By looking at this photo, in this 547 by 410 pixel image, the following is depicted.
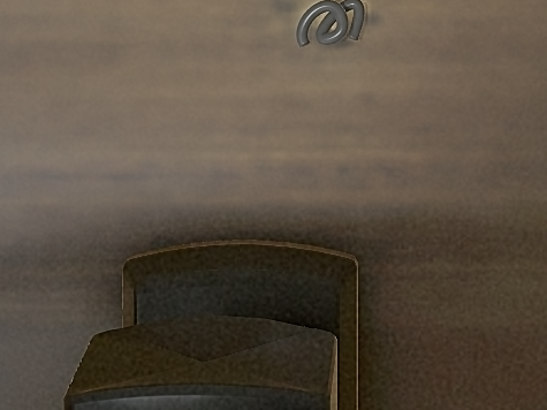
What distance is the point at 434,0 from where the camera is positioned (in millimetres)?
149

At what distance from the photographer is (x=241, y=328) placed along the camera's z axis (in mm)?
112

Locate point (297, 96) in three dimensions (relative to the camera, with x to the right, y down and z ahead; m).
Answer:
(0.004, -0.019, 0.151)

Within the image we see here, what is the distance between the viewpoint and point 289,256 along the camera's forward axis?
0.472ft

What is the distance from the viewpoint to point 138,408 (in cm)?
9.7

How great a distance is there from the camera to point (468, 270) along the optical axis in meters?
0.151

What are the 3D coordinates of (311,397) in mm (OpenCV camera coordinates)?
(4, 21, 97)

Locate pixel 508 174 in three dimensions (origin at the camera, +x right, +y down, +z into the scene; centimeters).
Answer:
(4.0, -0.5, 15.0)

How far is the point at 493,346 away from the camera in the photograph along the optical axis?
152mm

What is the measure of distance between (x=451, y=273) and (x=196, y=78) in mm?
55

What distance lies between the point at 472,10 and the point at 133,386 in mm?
88

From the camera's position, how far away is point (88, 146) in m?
0.154

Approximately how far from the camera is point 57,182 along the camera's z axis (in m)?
0.154

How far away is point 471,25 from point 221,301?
6.2cm

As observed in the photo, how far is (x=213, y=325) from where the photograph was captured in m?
0.112
